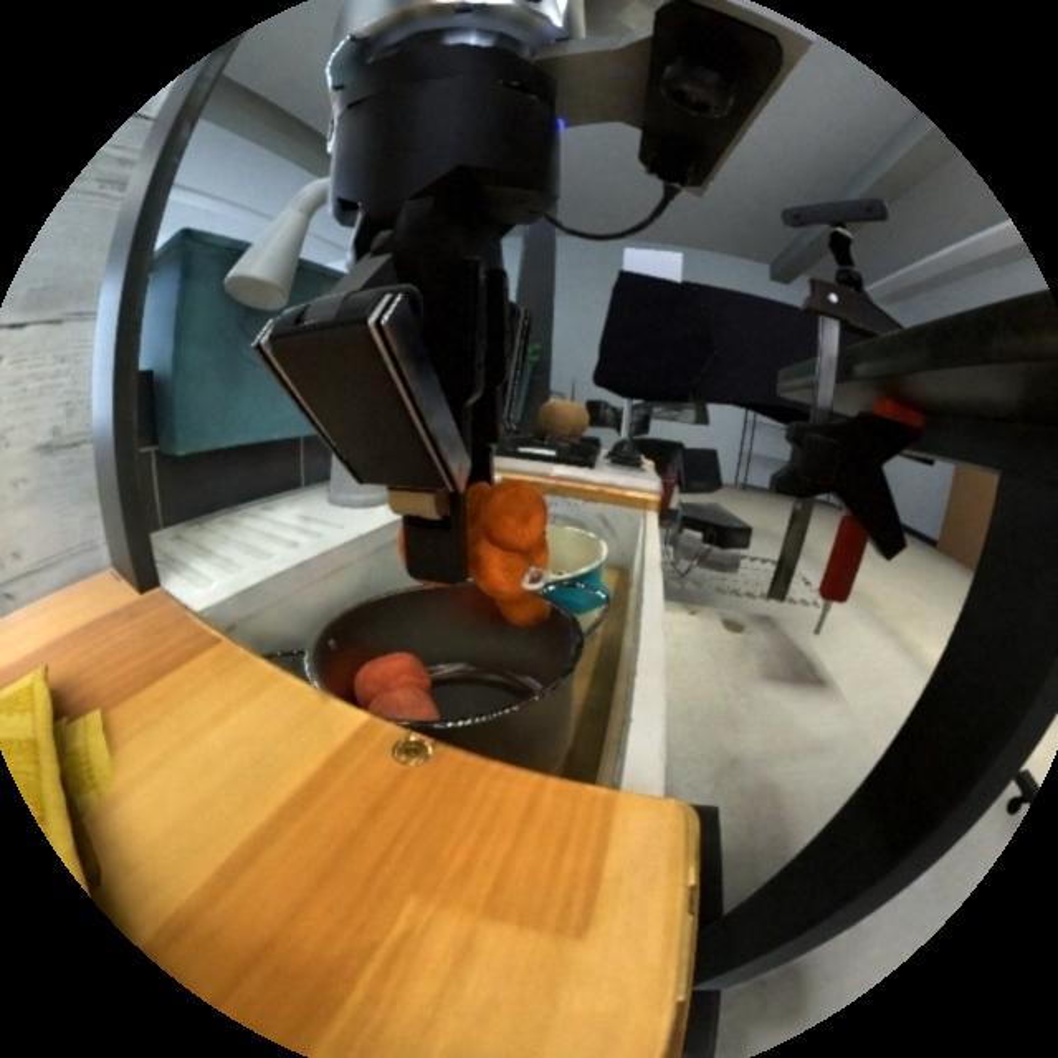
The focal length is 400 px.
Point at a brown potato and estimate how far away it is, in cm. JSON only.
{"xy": [551, 412], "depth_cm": 56.9}
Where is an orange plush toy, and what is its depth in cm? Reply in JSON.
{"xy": [493, 566], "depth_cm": 13.7}
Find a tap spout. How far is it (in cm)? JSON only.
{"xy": [262, 285], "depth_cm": 13.3}
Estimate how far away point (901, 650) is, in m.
1.052
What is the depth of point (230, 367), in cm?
16.5
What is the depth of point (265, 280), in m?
0.130
